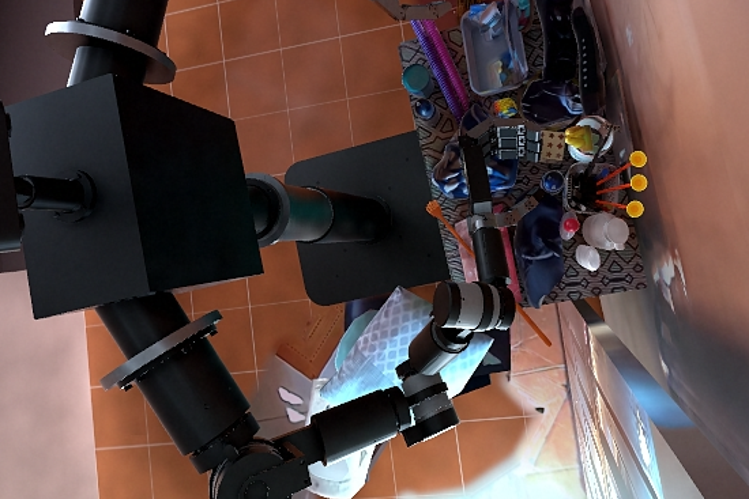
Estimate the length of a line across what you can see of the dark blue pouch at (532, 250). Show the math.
Real size ~ 9.4 cm
Edges: (514, 250), (562, 250)
Apparent size = 562 - 514 = 48 px
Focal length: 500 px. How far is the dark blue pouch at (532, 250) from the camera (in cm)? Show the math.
Depth = focal length * real size / apparent size = 500 * 9.4 / 48 = 97.9 cm
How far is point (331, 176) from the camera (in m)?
1.896
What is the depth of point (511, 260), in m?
1.005
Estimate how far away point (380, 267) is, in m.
1.844
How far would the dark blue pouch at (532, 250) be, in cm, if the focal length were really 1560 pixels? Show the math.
Depth = focal length * real size / apparent size = 1560 * 9.4 / 48 = 305.5 cm
